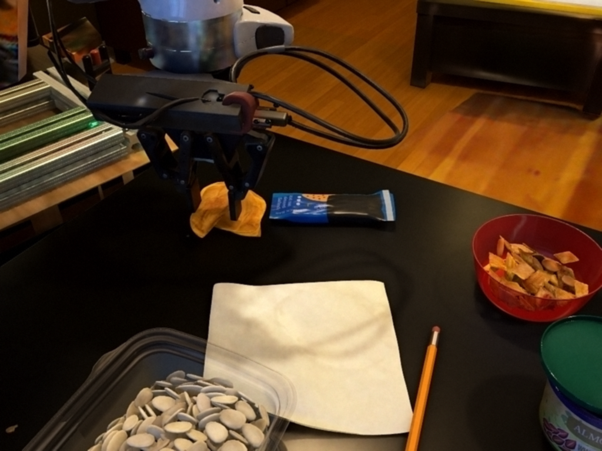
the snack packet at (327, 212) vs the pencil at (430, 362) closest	the pencil
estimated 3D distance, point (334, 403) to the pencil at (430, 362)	9 cm
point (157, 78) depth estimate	49 cm
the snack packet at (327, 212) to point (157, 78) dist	24 cm
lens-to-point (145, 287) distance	59 cm
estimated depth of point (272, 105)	249 cm
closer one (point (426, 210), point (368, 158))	point (426, 210)
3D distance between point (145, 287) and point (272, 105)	198 cm
